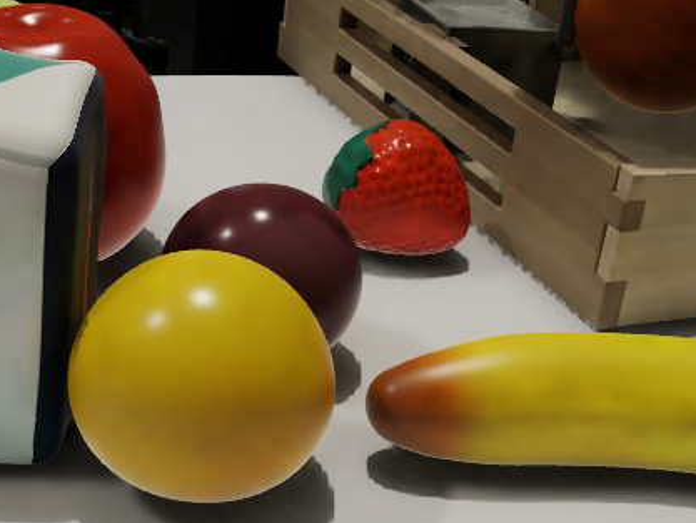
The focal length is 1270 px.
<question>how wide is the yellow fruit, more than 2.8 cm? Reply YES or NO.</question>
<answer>YES</answer>
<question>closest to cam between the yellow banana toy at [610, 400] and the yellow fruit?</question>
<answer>The yellow fruit</answer>
